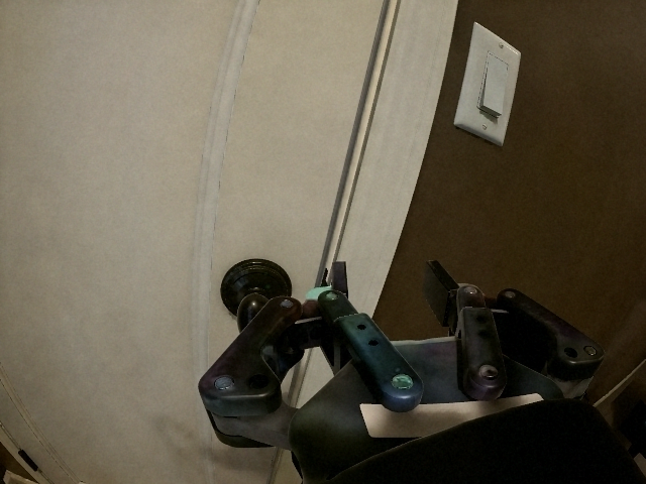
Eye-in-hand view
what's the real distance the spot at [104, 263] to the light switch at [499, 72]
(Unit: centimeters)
44.7cm
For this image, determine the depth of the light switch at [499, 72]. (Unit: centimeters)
23.8cm
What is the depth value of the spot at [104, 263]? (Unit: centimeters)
24.3cm
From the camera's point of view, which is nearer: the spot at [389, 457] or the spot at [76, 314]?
the spot at [389, 457]
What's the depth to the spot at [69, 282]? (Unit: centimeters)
23.9cm
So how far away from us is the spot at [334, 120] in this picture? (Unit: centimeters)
23.6cm
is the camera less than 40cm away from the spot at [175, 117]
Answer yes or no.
yes
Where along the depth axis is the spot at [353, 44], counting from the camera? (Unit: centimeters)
21.2cm
